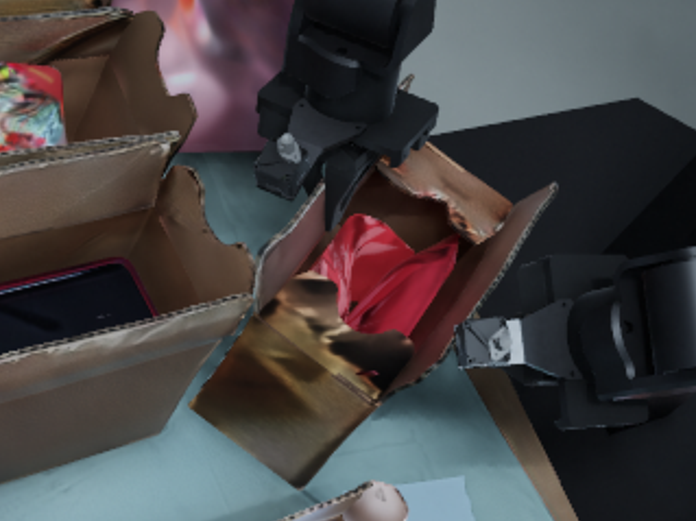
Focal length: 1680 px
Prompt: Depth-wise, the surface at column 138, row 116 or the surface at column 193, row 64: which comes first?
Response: The surface at column 138, row 116.

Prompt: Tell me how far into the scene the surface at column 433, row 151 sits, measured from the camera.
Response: ~47.6 inches.

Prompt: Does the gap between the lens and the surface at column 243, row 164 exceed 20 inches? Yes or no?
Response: Yes.

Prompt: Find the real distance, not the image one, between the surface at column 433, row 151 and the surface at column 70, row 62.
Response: ~10.4 inches.

